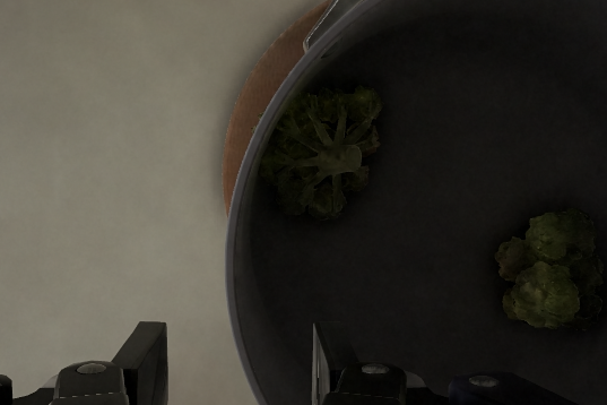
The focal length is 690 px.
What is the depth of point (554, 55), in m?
0.307
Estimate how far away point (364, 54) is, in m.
0.306
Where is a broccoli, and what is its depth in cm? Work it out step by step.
Location: (315, 158)
Opposite edges: (300, 214), (340, 89)
Size in pixels = √((340 - 300)² + (214 - 89)²) = 131 px
Real size ≈ 5.8 cm
Depth = focal length × real size / size in pixels = 690 × 5.8 / 131 = 30.5 cm
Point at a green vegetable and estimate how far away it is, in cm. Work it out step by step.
Location: (520, 260)
Opposite edges: (541, 215), (559, 325)
Size in pixels = √((559 - 541)² + (325 - 215)²) = 111 px
Real size ≈ 4.9 cm
Depth = focal length × real size / size in pixels = 690 × 4.9 / 111 = 30.5 cm
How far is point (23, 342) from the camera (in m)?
0.343
